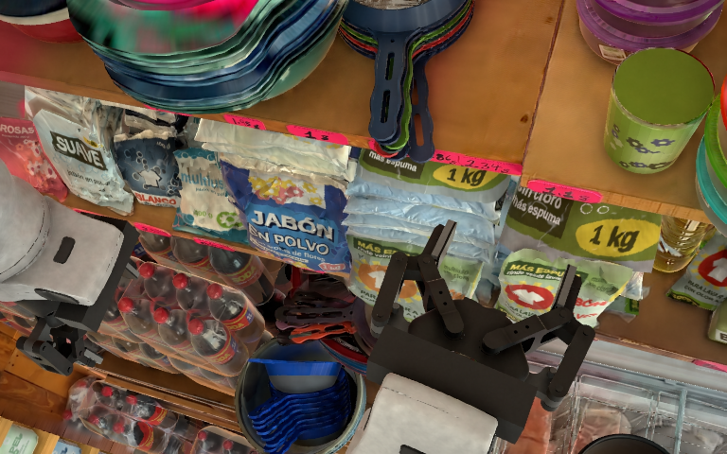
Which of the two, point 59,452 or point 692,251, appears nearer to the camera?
point 692,251

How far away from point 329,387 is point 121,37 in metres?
0.978

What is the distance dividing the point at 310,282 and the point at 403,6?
0.666m

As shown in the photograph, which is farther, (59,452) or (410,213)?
(59,452)

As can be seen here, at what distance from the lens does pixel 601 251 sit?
80.5cm

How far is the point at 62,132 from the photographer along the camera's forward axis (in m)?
1.047

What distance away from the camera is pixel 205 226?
1.090 metres

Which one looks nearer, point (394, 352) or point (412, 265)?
point (394, 352)

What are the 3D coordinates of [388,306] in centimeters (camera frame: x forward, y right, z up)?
(48.8, 1.7, -5.5)

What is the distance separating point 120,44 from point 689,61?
0.455m

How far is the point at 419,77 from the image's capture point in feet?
2.368

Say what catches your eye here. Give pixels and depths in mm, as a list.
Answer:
- white detergent bag (73, 166): 1090 mm
- wrapped cola bottle packs (168, 317): 1271 mm
- blue strainer (392, 26): 692 mm

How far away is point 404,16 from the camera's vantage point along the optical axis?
68.4 cm

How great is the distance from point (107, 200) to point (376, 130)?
0.667 meters

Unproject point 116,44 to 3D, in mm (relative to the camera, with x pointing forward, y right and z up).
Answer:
(566, -195, 144)

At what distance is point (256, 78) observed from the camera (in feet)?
1.936

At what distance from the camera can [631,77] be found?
1.900 ft

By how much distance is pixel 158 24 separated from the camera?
0.561m
